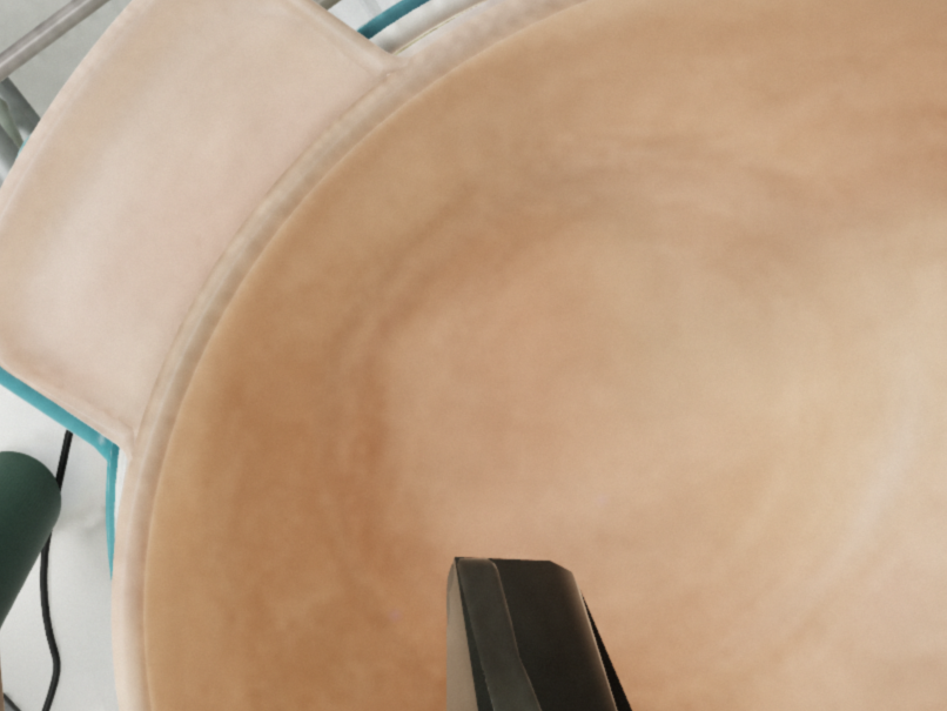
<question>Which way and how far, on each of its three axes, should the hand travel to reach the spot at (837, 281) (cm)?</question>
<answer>Right 7.2 centimeters, up 0.7 centimeters, forward 7.7 centimeters</answer>
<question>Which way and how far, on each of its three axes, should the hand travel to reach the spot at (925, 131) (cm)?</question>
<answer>Right 7.4 centimeters, up 2.9 centimeters, forward 6.4 centimeters</answer>
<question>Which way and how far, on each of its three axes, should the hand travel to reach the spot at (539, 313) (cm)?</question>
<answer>Right 3.3 centimeters, up 0.3 centimeters, forward 7.6 centimeters</answer>
